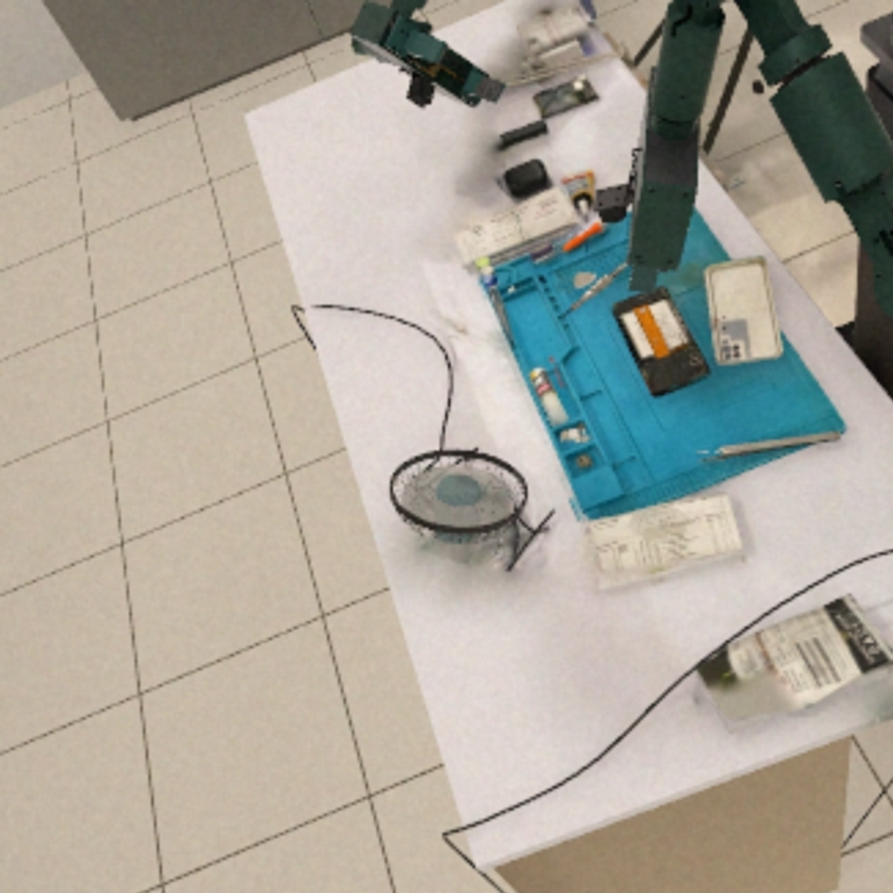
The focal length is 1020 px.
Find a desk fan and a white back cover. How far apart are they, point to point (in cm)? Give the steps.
Desk fan: pixel (457, 493), depth: about 109.7 cm
White back cover: pixel (740, 287), depth: about 126.4 cm
Difference across the image: about 42.8 cm
Depth difference = 126.4 - 109.7 = 16.7 cm
Distance = sqrt(difference across the image^2 + depth difference^2) = sqrt(42.8^2 + 16.7^2) = 45.9 cm
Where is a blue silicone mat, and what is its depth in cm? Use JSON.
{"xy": [608, 402], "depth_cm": 121.3}
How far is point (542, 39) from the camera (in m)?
1.641
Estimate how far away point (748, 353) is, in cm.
120.3
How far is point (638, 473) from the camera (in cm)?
114.7
